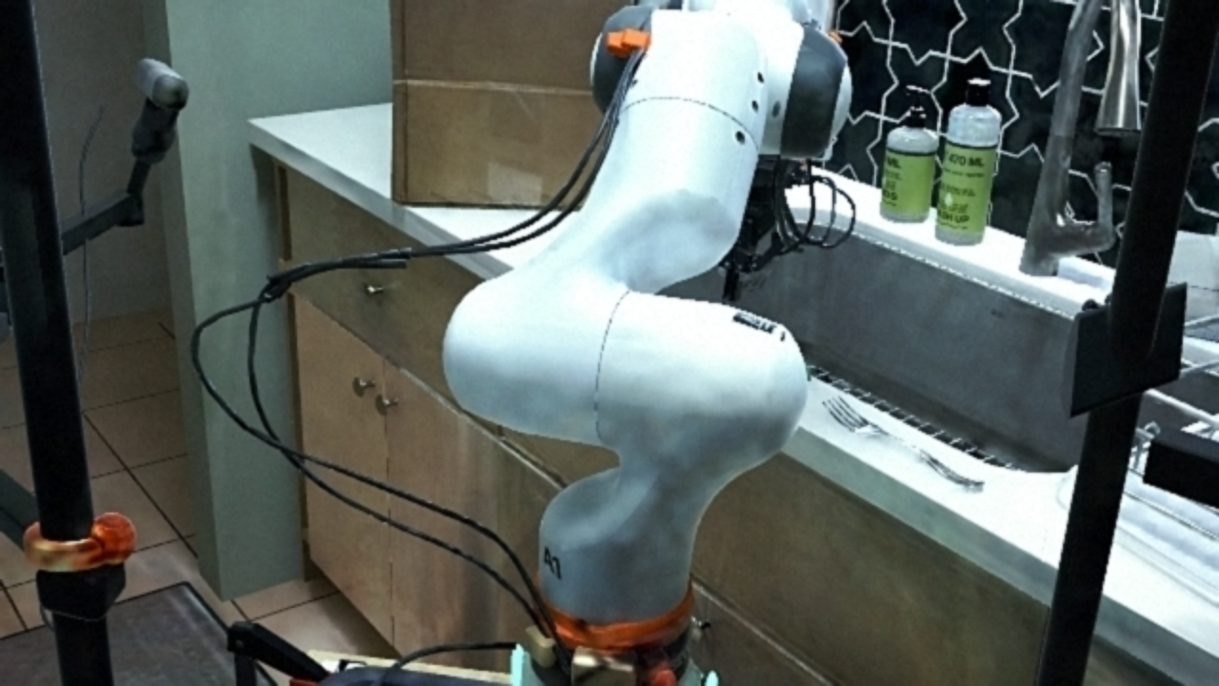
[request] is the tall green bottle at column 981, row 145 thinner than 0.036 m across
Return a boolean.
[reply] False
[request] How big is the tall green bottle at column 981, row 145 along its longest side? No need to be exact.
[reply] 0.2 m
[request] In terms of depth, which comes first from the camera: the tall green bottle at column 981, row 145 or the curved spout at column 1119, row 124?
[reply] The curved spout
